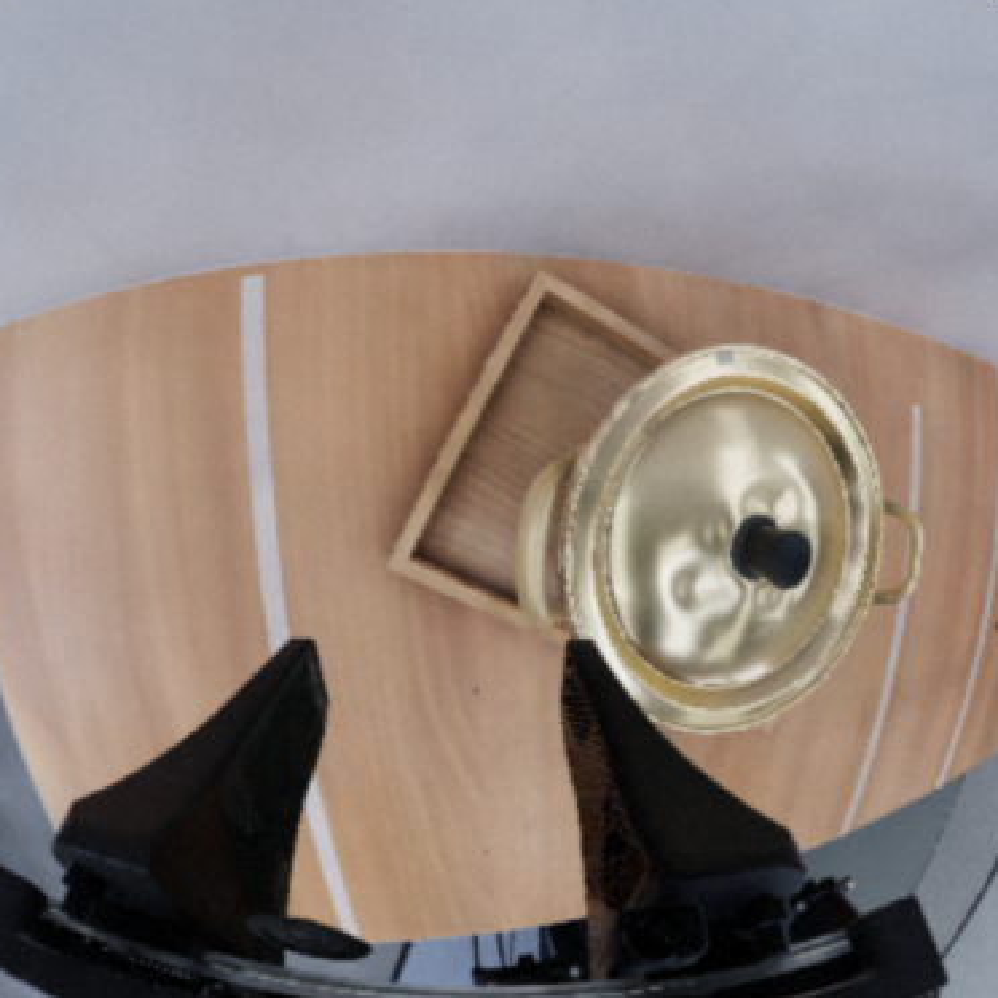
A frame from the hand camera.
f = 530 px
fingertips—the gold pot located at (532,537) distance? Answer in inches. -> 2.4 inches
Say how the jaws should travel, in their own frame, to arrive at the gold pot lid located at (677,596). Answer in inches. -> Right: 3.3 inches, down: 1.2 inches, forward: 2.9 inches
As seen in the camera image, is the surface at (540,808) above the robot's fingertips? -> No
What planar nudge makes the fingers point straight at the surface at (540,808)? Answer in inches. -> Right: 1.6 inches, down: 8.3 inches
